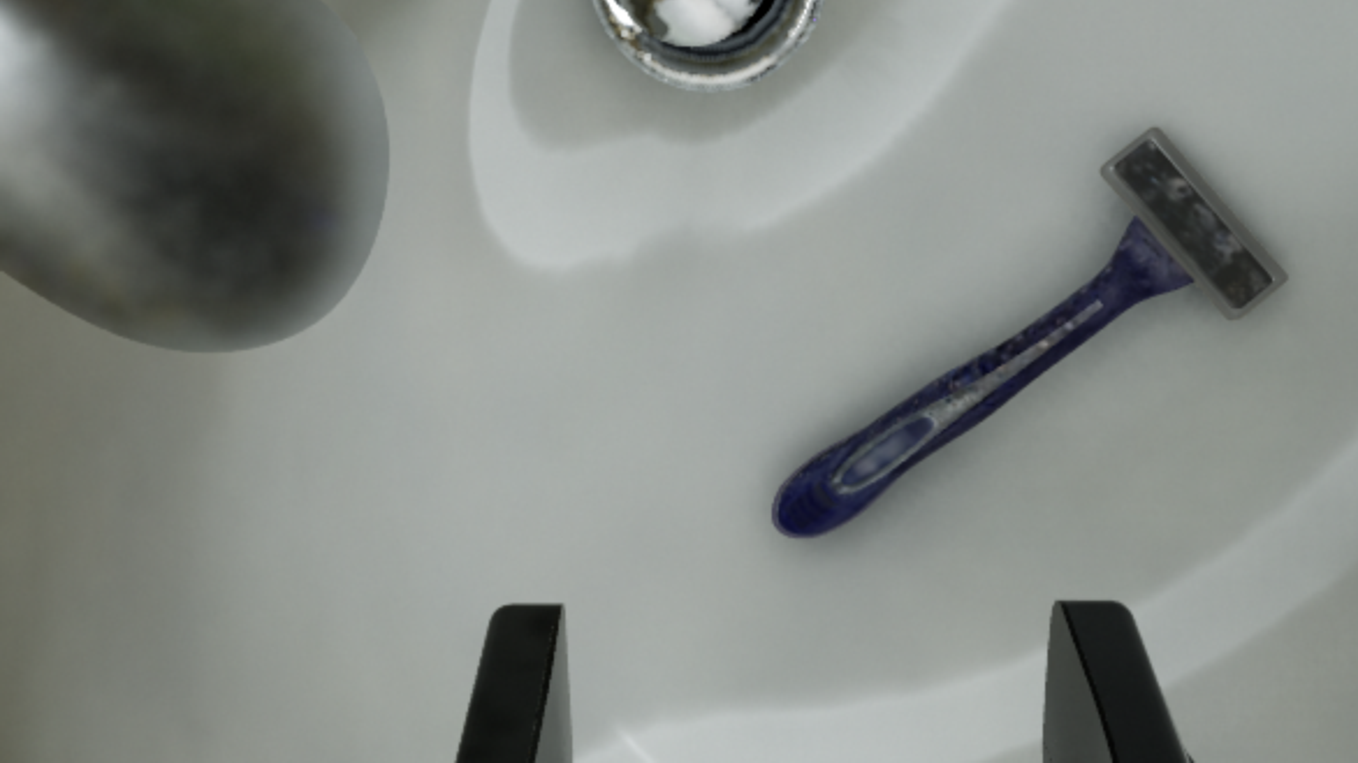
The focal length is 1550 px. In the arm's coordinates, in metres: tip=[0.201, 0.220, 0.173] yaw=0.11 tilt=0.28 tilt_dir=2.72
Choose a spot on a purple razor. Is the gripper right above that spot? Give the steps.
Purple razor: at (1234, 267)
Where the gripper would land: (991, 232)
Error right in the image: about 0.051 m
Error up in the image: about -0.002 m
Image right, in the arm's axes = (cos(yaw), sin(yaw)) = (cos(0.11), sin(0.11)) = (0.994, 0.110)
Image up, in the arm's axes = (-sin(yaw), cos(yaw)) = (-0.110, 0.994)
Move = error right * image right + error up * image up = 0.051 * (0.994, 0.110) + (-0.002) * (-0.110, 0.994) = (0.051, 0.004) m
Target = tip + move = (0.201, 0.220) + (0.051, 0.004) = (0.252, 0.224) m
Distance to move = sqrt(0.051^2 + 0.004^2) = 0.051 m
Lined up (within 0.02 m)? 0.051 >= 0.02, so no
